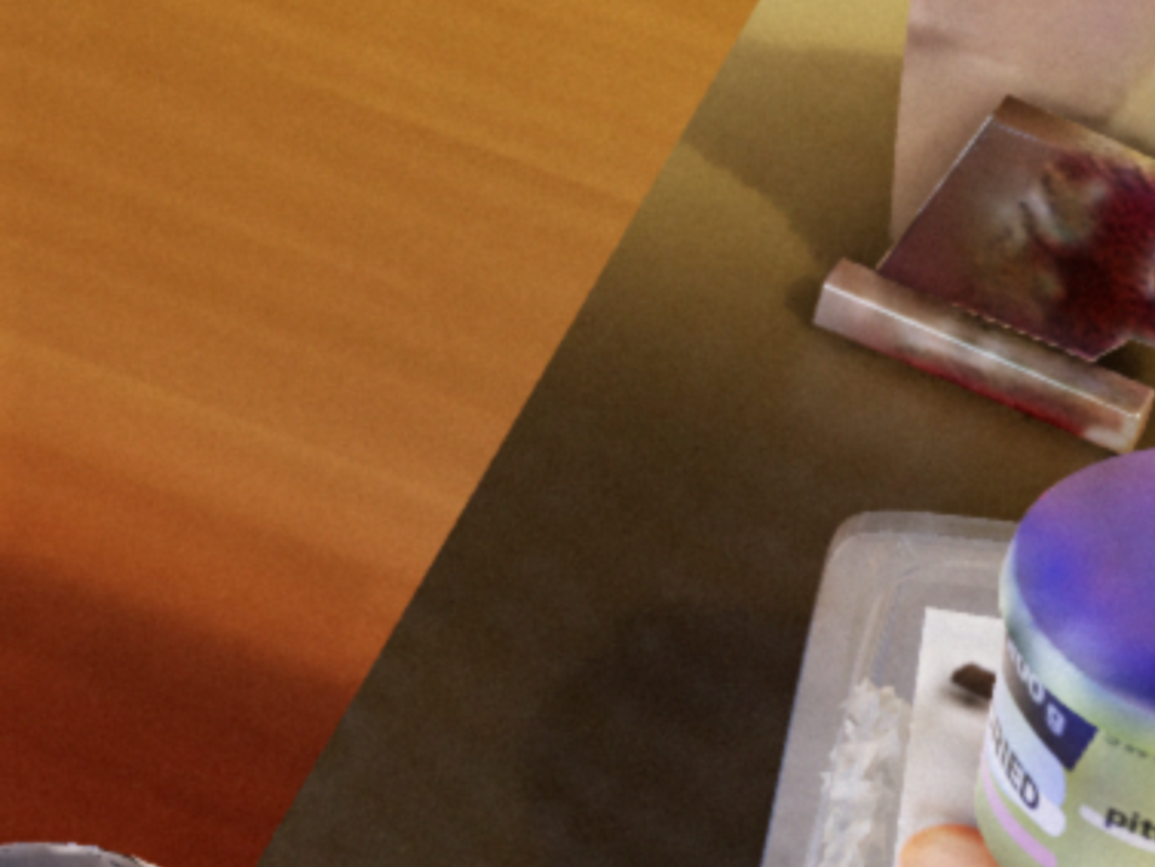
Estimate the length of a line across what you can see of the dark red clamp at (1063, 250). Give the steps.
True size ≈ 6.6 cm
Endpoints: (997, 400), (1112, 141)
Size in the image = √((1112 - 997)² + (400 - 141)²) = 283 px
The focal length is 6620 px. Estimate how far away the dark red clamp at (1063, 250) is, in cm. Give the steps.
Distance from the camera = focal length × true size / size in the image = 6620 × 6.6 / 283 = 154.4 cm
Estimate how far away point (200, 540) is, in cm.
257.4
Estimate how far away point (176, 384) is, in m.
2.64
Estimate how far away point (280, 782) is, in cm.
248.0
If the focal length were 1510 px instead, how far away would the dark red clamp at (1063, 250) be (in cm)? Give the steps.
Distance from the camera = focal length × true size / size in the image = 1510 × 6.6 / 283 = 35.2 cm
